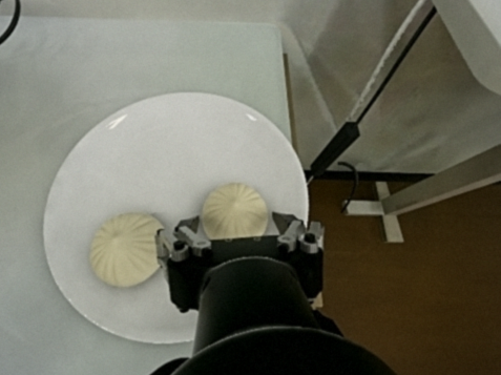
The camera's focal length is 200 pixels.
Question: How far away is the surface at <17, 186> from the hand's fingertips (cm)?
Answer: 29.8 cm

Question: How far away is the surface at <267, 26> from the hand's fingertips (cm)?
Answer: 40.7 cm

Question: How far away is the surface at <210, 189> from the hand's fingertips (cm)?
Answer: 5.3 cm

